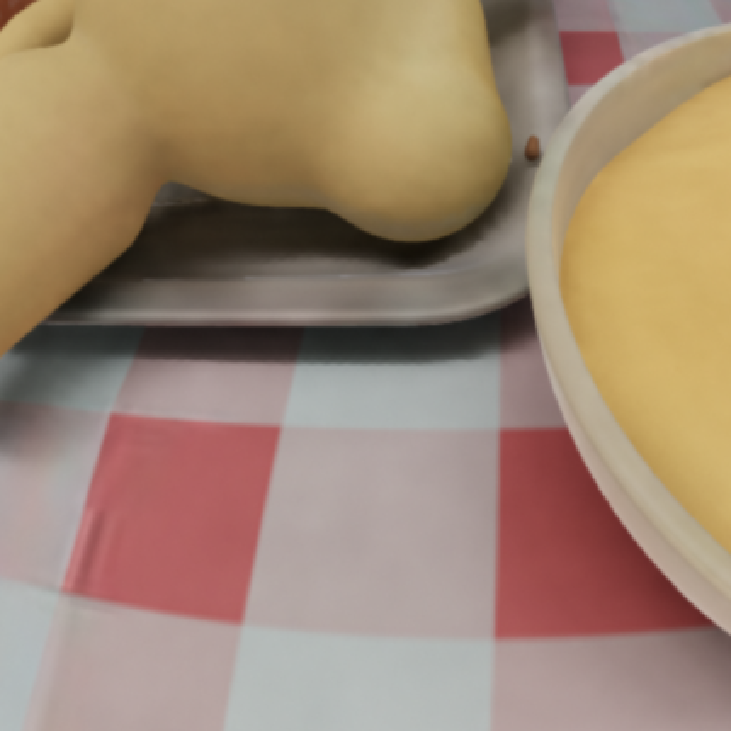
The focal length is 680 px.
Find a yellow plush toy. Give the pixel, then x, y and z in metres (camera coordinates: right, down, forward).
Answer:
[281,22], at (-0.017, -0.059, 0.109)

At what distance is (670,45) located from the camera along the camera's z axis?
9.1 centimetres

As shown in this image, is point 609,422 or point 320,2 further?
point 320,2

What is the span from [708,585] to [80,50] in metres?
0.14

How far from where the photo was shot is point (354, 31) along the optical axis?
114mm

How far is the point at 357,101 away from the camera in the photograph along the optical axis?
0.12 meters

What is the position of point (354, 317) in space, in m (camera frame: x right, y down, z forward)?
(-0.002, -0.009, 0.124)

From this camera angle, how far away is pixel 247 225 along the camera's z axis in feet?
0.56

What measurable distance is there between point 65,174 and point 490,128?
8.3cm

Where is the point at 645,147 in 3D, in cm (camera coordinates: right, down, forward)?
(4.2, -3.3, 9.4)

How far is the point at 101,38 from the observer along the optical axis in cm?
11.6

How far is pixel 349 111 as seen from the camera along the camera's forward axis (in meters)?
0.12

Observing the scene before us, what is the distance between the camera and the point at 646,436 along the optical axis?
0.208ft

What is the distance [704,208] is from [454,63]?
6.7 cm

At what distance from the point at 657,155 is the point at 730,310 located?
0.03m

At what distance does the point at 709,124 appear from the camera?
0.09m
